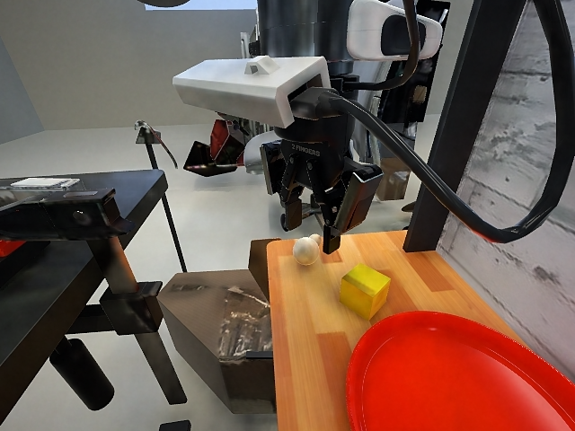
Query: Need the farther of the surface at (141, 405) and the yellow block at (359, 281) from the camera.
Result: surface at (141, 405)
Query: Need the farther of the surface at (246, 73) and the surface at (486, 214) from the camera.
Result: surface at (486, 214)
Query: Need the farther of the surface at (130, 375) and the surface at (283, 151) from the camera.
Result: surface at (130, 375)
Query: please estimate depth for the surface at (499, 72)
In cm, please. Round it.
Result: 27
Query: Report the depth value at the surface at (494, 106). In cm, please. Round it.
Result: 28
Query: How far off is the surface at (130, 375) from the yellow block at (359, 281)? In cm, please. Round it.
Result: 84
Query: how far away is the surface at (486, 214) from the surface at (494, 106)
In cm, please. Round it.
Result: 12
